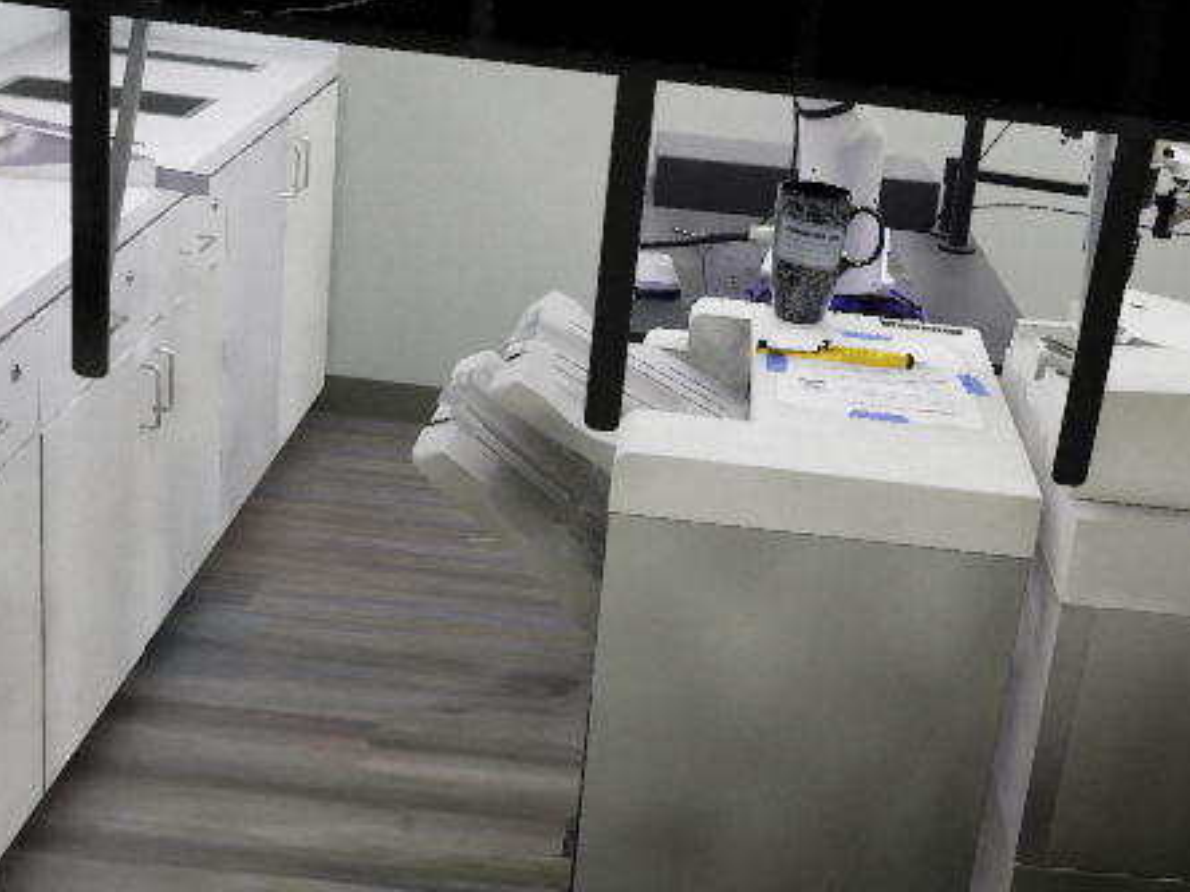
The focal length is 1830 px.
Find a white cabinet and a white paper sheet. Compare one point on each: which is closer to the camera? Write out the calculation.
White cabinet: pixel (258, 172), depth ≈ 345.4 cm
White paper sheet: pixel (917, 387), depth ≈ 198.7 cm
Compare the depths: 198.7 < 345.4
Answer: white paper sheet
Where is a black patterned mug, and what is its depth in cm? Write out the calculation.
Pixel: (818, 226)
Edges: (828, 184), (828, 305)
Span in the image = 305 - 184 = 121 px
True span ≈ 14.4 cm
Depth = focal length * true span / span in the image = 1830 * 14.4 / 121 = 217.8 cm
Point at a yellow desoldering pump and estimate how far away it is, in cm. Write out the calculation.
Pixel: (867, 357)
Edges: (755, 343), (926, 363)
Span in the image = sqrt((926 - 755)^2 + (363 - 343)^2) = 172 px
True span ≈ 19.2 cm
Depth = focal length * true span / span in the image = 1830 * 19.2 / 172 = 204.3 cm
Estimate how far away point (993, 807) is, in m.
1.894
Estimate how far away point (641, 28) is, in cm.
137.6
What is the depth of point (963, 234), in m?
2.925
